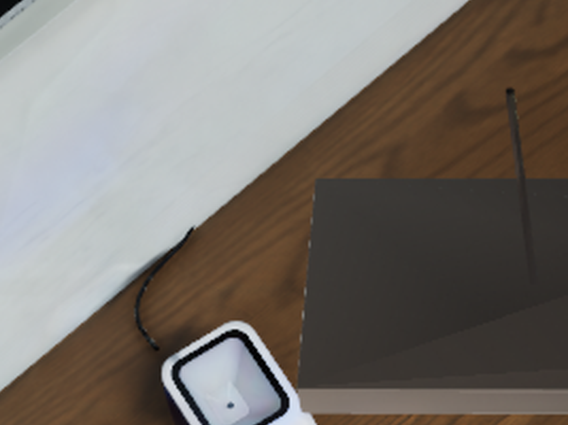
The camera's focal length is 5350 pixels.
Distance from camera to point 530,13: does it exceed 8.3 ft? yes
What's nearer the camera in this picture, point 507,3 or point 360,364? point 360,364
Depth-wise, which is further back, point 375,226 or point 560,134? point 560,134
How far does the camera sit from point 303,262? 14.8 ft
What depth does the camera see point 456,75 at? 15.1 ft
